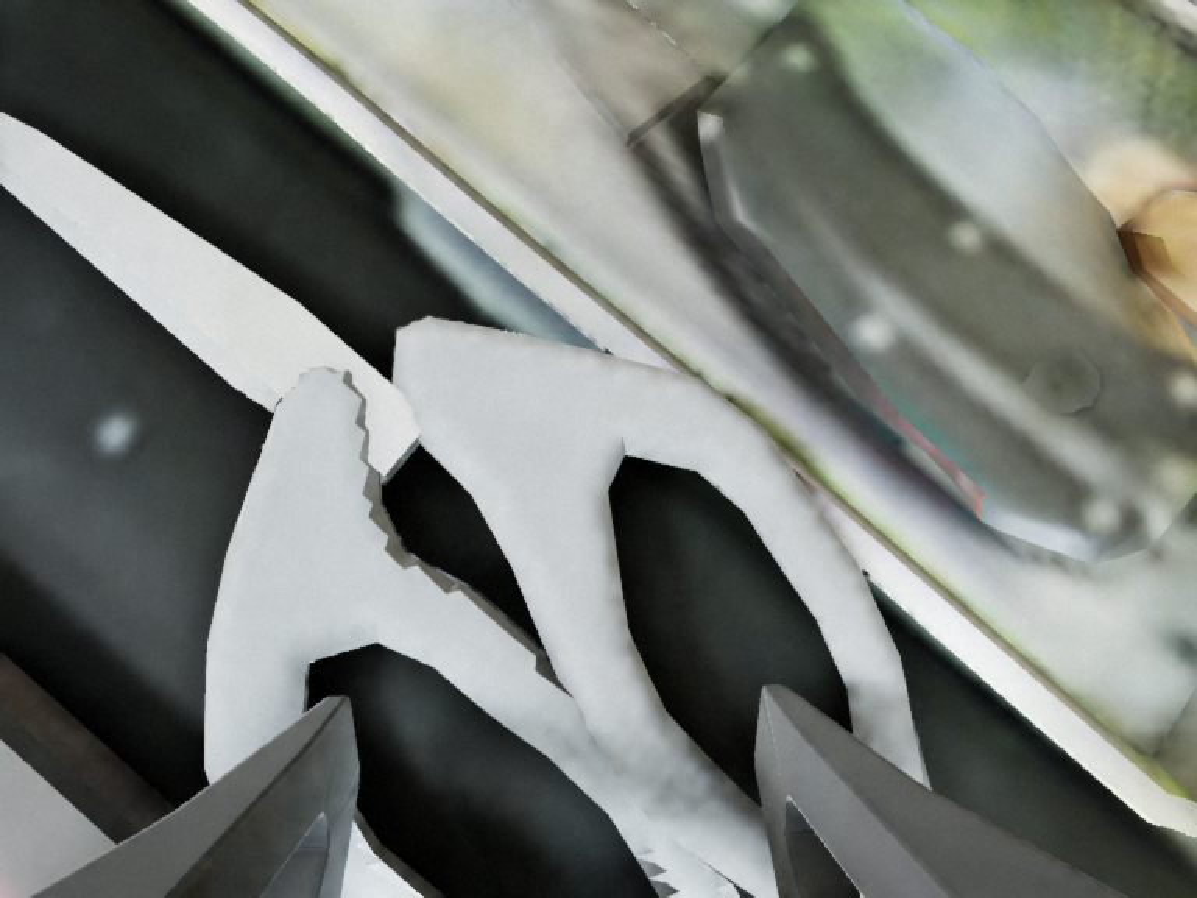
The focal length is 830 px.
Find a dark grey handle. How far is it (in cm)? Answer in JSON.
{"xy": [945, 256], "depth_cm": 14.9}
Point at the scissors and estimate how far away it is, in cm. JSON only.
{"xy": [544, 418], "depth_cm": 12.5}
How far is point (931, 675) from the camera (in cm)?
13.7
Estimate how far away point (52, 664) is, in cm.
12.7
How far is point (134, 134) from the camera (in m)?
0.150
